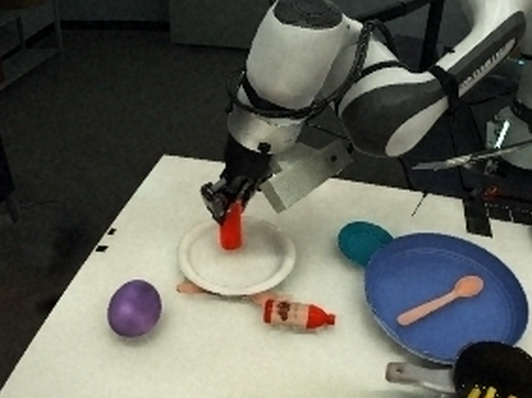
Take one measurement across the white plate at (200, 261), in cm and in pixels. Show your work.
Actual span ≈ 17.7 cm
Edges: (176, 255), (295, 255)
Apparent span = 295 − 176 = 119 px
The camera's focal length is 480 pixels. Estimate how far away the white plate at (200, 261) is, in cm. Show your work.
Depth = focal length × actual span / apparent span = 480 × 17.7 / 119 = 71.4 cm
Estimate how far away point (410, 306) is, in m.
0.664
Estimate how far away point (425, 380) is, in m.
0.488
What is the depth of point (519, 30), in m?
0.472
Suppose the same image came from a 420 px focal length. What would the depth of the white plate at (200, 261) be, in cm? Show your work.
Depth = focal length × actual span / apparent span = 420 × 17.7 / 119 = 62.5 cm
